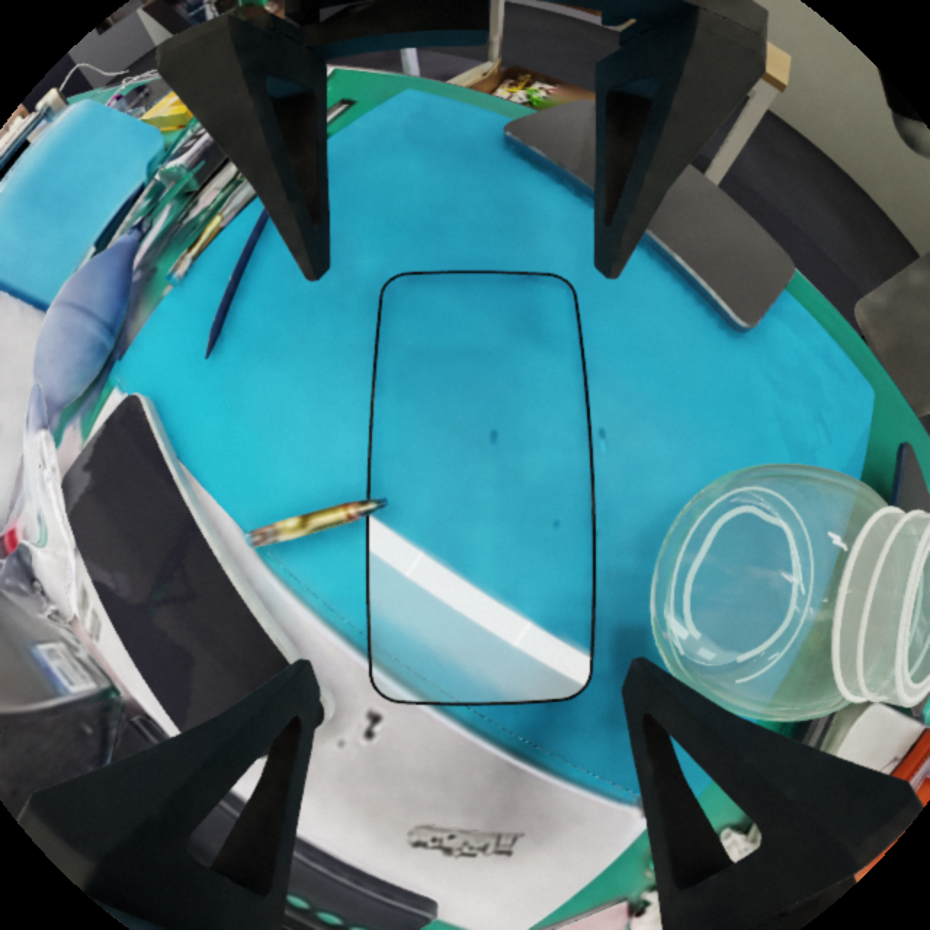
| vertical TCP jog to pixel (313, 465) in wrist frame | Up: 41 mm. |
| sideways and up-down end effector shift to the blue rubber air blower near (69, 365) | Left: 174 mm, up: 88 mm. |
| the dark grey phone near (725, 257) position wrt fingertips | Right: 111 mm, up: 124 mm, forward: 85 mm. |
